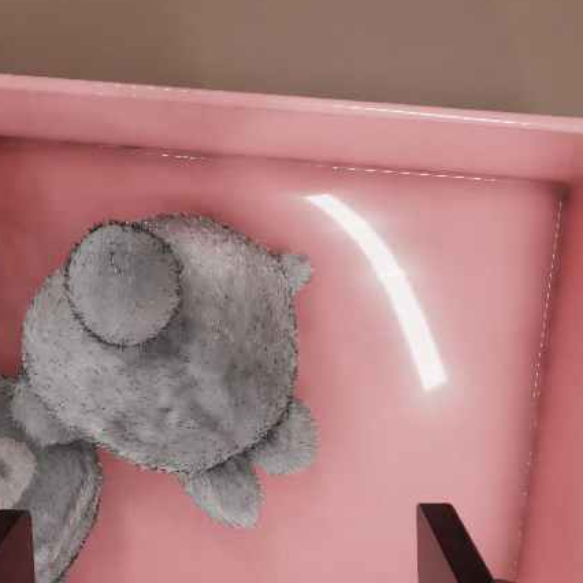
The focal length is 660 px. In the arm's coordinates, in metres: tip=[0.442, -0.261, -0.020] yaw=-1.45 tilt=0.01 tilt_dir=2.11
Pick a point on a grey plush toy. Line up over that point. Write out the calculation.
Grey plush toy: pixel (170, 356)
Where the gripper would land: (239, 442)
Error right in the image ≈ -0.017 m
Error up in the image ≈ 0.034 m
Image right, in the arm's axes = (cos(yaw), sin(yaw)) = (cos(-1.45), sin(-1.45)) = (0.121, -0.993)
Image up, in the arm's axes = (-sin(yaw), cos(yaw)) = (0.993, 0.121)
Move = error right * image right + error up * image up = -0.017 * (0.121, -0.993) + 0.034 * (0.993, 0.121) = (0.032, 0.021) m
Goal = tip + move = (0.442, -0.261) + (0.032, 0.021) = (0.474, -0.240) m
Distance to move = sqrt(0.032^2 + 0.021^2) = 0.038 m
Lined up before the move (within 0.02 m)? 0.038 >= 0.02, so no
